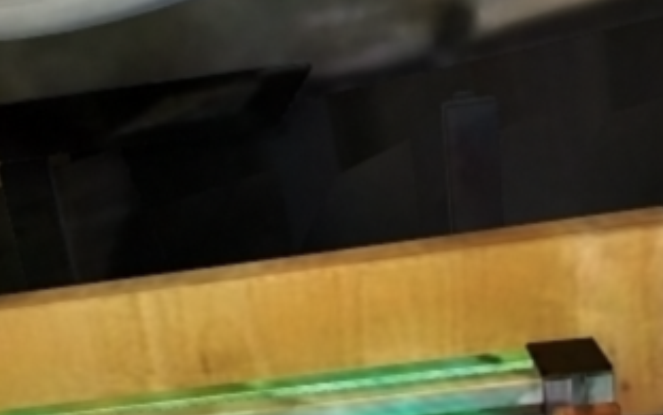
Can you tell how far the point at (x=22, y=105) is from the camera?
1. 62 centimetres
2. 122 centimetres
Answer: 2
Is the point at (x=173, y=375) further away from the camera than the point at (x=617, y=3)?
1. Yes
2. No
Answer: 2
Need depth of the point at (x=602, y=190) from the camera.
1. 18 centimetres
2. 139 centimetres
3. 71 centimetres
4. 36 centimetres
Answer: 2
Nearer to camera: the point at (x=319, y=147), or the point at (x=283, y=335)?
1. the point at (x=319, y=147)
2. the point at (x=283, y=335)
Answer: 2
what depth is the point at (x=625, y=39) at
1. 250 centimetres
2. 132 centimetres
Answer: 2
Find the real distance, not the image one, between the point at (x=617, y=3) and the point at (x=22, y=105).
1. 40 centimetres
2. 75 centimetres
Answer: 2
